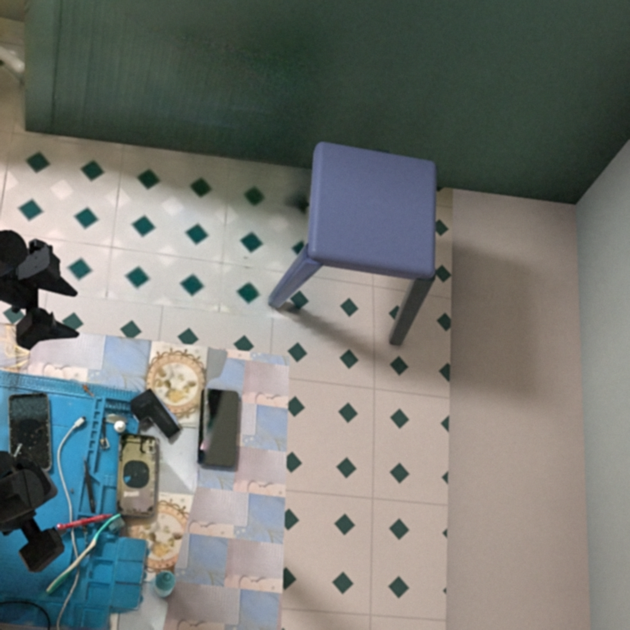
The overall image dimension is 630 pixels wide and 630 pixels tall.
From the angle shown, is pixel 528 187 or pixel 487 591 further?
pixel 528 187

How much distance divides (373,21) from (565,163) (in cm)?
85.8

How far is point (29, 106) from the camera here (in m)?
3.027

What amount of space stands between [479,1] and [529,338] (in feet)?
3.377

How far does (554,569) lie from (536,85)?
4.156 ft

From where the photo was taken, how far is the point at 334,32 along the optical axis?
2.779 m

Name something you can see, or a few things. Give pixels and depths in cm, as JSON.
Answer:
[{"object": "blue stool", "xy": [397, 198], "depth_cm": 288.2}, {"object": "gold phone back housing", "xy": [130, 473], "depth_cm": 207.2}, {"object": "black phone", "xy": [217, 422], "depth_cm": 215.2}]

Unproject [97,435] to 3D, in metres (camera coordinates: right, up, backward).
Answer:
(-0.396, -0.218, -2.091)

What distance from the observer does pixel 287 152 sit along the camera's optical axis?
3.242m

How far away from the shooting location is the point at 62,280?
6.142ft

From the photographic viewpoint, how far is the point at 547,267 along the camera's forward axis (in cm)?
340.8

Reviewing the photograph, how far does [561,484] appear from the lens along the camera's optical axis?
10.284ft

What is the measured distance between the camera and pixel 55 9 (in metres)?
2.689

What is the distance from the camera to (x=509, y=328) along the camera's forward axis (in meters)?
3.289

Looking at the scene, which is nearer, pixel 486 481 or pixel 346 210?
pixel 346 210

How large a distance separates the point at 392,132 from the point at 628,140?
666mm

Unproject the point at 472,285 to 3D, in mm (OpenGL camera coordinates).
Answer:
(455, 84, -3314)

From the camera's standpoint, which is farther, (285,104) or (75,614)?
(285,104)
